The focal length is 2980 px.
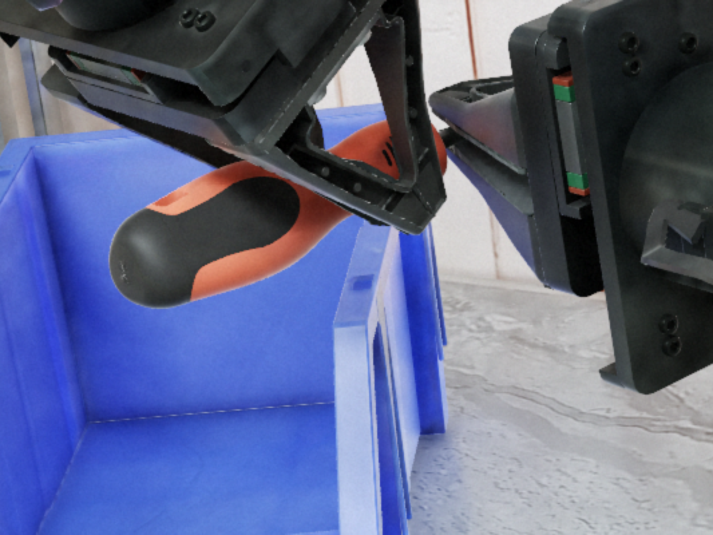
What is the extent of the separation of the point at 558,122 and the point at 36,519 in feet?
1.142

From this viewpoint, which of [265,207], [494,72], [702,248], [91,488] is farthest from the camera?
[494,72]

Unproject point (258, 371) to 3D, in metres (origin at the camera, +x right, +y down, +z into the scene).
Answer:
(-0.036, 0.038, 1.087)

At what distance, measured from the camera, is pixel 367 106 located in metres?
1.055

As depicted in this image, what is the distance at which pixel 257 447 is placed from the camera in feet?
3.480

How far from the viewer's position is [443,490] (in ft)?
3.340

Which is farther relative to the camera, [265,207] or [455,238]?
[455,238]

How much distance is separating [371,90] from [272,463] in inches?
9.68

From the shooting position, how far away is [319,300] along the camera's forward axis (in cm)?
107.4

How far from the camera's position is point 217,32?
69.8 centimetres

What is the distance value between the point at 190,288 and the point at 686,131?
132 mm

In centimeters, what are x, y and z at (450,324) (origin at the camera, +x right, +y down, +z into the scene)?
(3.6, 2.2, 115.4)

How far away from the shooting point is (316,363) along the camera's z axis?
108.3cm

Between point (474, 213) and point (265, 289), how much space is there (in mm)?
181

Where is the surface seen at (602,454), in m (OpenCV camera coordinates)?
(0.085, 0.064, 1.027)

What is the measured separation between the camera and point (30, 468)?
102.0 centimetres

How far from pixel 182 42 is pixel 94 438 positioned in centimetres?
40.5

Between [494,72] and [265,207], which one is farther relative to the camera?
[494,72]

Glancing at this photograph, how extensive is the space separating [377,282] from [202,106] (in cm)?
19.4

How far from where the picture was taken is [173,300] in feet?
2.465

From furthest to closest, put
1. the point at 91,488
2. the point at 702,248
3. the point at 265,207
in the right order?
the point at 91,488, the point at 265,207, the point at 702,248

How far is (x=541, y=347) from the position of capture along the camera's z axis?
112.1 cm
